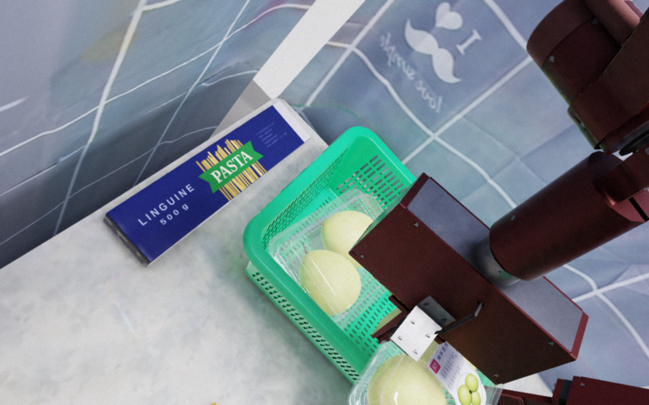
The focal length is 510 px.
1. How far does the camera sit from the blue pasta box seen at x=218, y=178 (centimetres)? Round it. Digits only.
60
2. From the camera, how far is the green plastic bin seen at x=311, y=188 (centimetres)? Round it. Digits only.
61
3. Seen from the camera, which is farther off, the spot at pixel x=546, y=35 or the spot at pixel x=316, y=200?
spot at pixel x=316, y=200
4. what depth is the spot at pixel x=135, y=233 at
Measure in centimetres. Round it. Digits only.
53
5. the camera and the spot at pixel x=33, y=147 less than 100 cm apart? Yes or no?
Yes.
6. nearer the camera? the spot at pixel x=232, y=66 or the spot at pixel x=585, y=64
spot at pixel x=585, y=64
7. What depth would a depth sensor at the camera report for the spot at pixel x=378, y=117 (centimetres)? Round it. Digits only.
68
